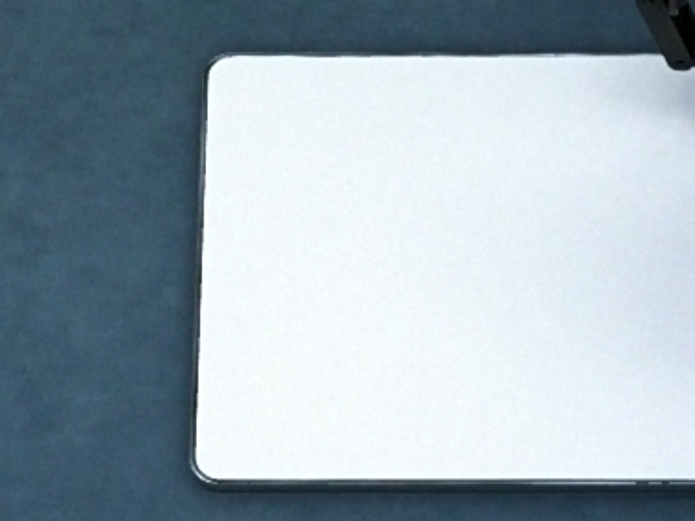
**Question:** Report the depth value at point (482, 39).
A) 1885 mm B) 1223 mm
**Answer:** B

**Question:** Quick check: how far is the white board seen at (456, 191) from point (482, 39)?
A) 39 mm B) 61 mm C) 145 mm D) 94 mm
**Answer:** D

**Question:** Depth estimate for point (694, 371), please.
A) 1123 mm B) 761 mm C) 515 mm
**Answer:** A

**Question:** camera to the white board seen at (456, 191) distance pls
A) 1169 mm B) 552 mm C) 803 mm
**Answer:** A

